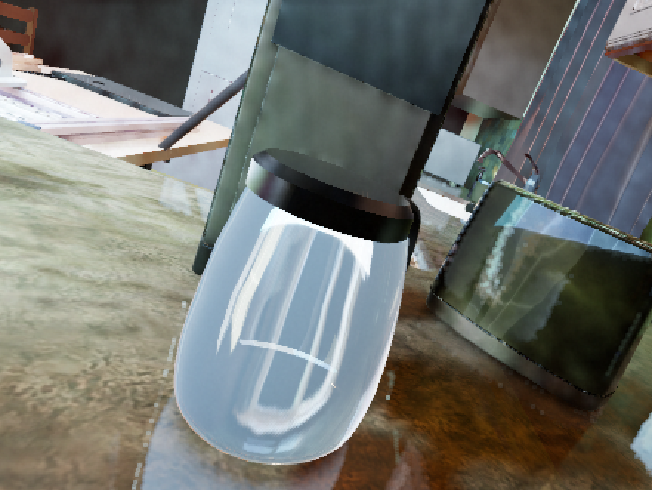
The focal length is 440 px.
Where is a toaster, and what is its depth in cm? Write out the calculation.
Position in the image: (584, 311)
Edges: (451, 247), (641, 338)
Size in the image = √((641 − 451)² + (338 − 247)²) = 211 px
Real size ≈ 23.0 cm
Depth = focal length × real size / size in the image = 440 × 23.0 / 211 = 48.0 cm
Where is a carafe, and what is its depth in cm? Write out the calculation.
Position in the image: (290, 353)
Edges: (245, 460), (342, 168)
Size in the image = √((342 − 245)² + (460 − 168)²) = 308 px
Real size ≈ 17.0 cm
Depth = focal length × real size / size in the image = 440 × 17.0 / 308 = 24.3 cm
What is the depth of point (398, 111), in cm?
40.9
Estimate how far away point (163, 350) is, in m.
0.31
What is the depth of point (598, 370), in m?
0.46
